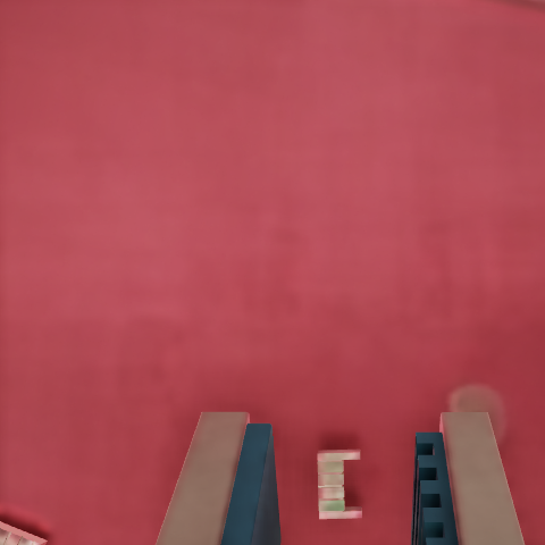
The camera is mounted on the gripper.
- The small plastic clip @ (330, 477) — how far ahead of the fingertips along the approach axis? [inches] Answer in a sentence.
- The remaining forward travel before the fingers are even with the small plastic clip @ (330, 477) is 1 in.
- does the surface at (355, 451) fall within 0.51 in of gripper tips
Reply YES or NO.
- NO
